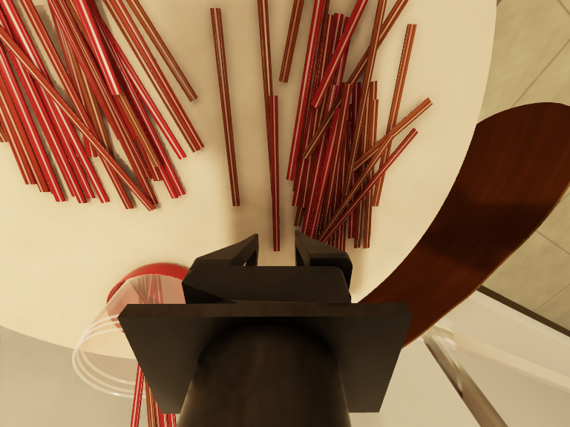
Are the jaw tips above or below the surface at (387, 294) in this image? The jaw tips appear above the surface at (387, 294) in the image.
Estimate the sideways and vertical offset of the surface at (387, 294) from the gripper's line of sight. You'd go 0.219 metres to the right and 0.258 metres down.
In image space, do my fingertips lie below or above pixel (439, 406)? The fingertips appear above pixel (439, 406) in the picture.
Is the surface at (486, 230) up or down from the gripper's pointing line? In the end effector's frame, the vertical direction toward the surface at (486, 230) is down.
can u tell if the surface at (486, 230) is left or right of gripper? For the surface at (486, 230), it's right.
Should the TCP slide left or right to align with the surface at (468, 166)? Right, I think.
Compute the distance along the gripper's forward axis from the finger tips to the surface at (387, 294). 0.196 metres along the approach axis.
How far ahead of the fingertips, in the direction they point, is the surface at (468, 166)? Around 0.237 metres forward.
